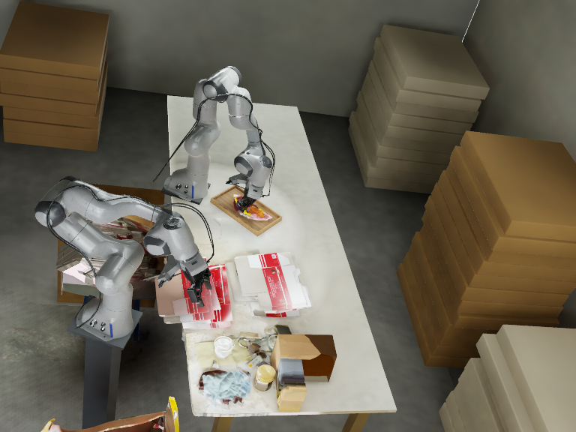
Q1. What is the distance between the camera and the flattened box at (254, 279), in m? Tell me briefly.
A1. About 3.12 m.

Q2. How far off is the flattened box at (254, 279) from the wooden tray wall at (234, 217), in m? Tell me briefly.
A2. Looks like 0.44 m.

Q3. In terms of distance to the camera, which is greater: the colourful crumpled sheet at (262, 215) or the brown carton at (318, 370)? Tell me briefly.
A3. Probably the colourful crumpled sheet.

